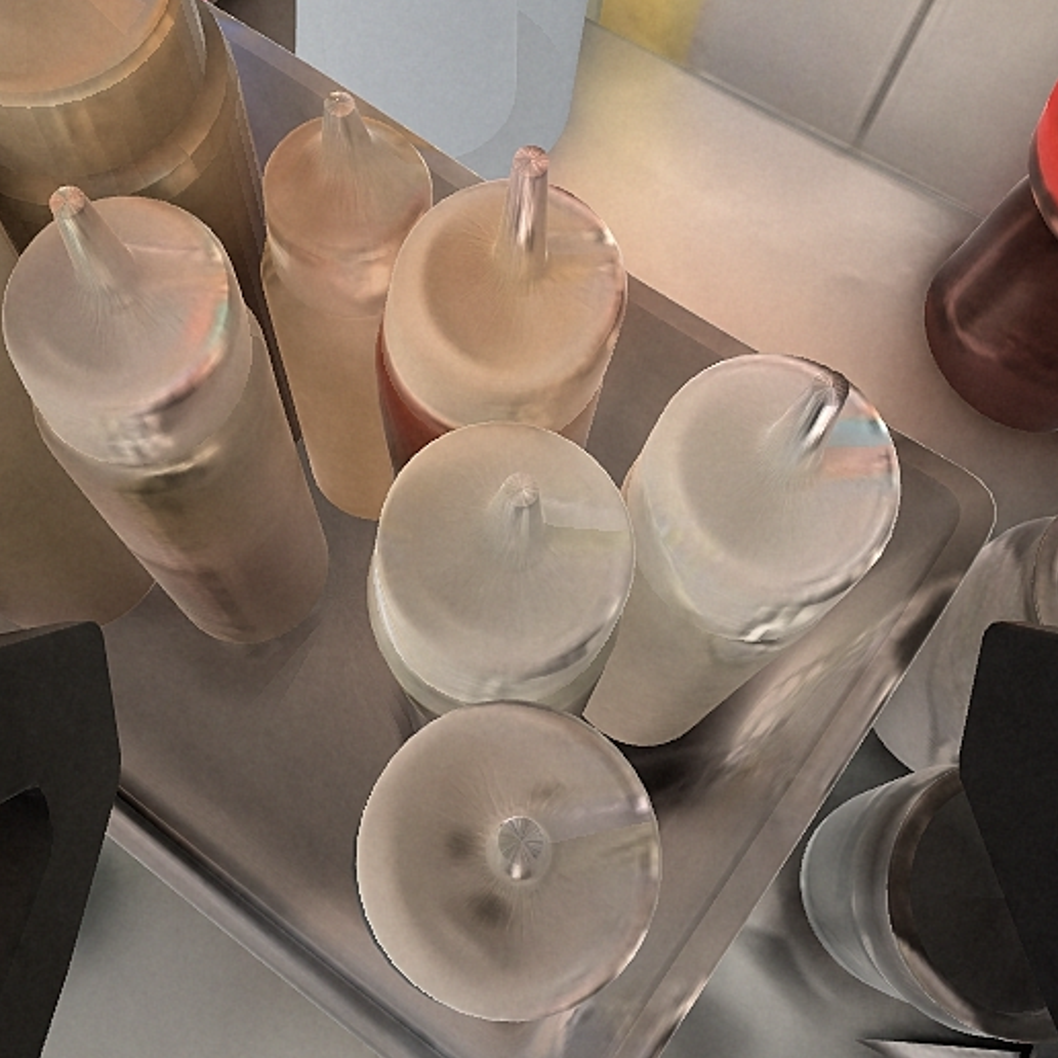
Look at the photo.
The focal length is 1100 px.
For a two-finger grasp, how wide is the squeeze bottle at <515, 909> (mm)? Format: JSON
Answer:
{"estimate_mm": 48}
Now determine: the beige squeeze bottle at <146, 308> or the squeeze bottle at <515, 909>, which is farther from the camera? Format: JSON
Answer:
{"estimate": "beige squeeze bottle"}
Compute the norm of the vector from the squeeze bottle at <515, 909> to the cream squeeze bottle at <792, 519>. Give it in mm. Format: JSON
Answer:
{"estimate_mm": 80}
